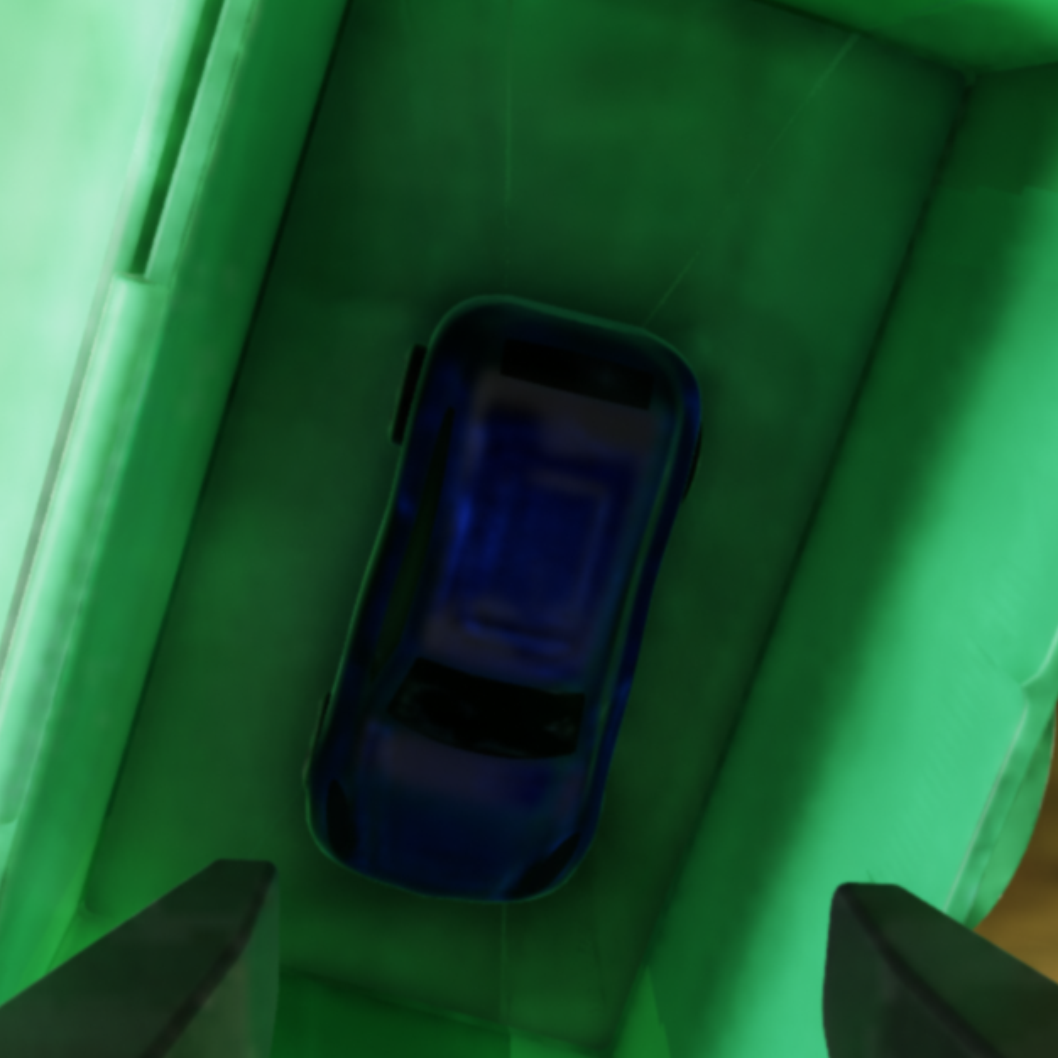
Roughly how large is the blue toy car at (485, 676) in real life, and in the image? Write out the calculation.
Real size ≈ 6.8 cm
Endpoints: (430, 897), (576, 312)
Size in pixels = √((576 − 430)² + (897 − 312)²) = 603 px
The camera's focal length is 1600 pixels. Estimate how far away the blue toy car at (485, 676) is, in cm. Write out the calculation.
Distance = focal length × real size / size in pixels = 1600 × 6.8 / 603 = 18.0 cm
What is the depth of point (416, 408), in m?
0.165
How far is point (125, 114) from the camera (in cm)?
14.2
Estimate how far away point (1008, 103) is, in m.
0.163
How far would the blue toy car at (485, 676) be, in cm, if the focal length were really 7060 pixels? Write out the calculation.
Distance = focal length × real size / size in pixels = 7060 × 6.8 / 603 = 79.6 cm
